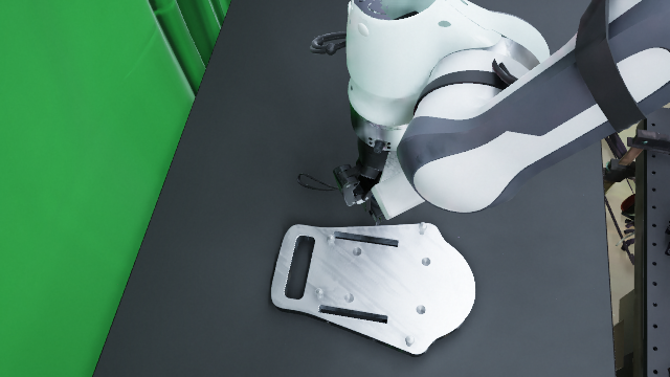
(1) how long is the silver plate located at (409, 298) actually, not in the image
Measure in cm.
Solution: 28.1 centimeters
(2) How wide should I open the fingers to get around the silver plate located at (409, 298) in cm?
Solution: 16.8 centimeters
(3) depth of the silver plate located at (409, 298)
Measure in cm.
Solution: 73.2 centimeters
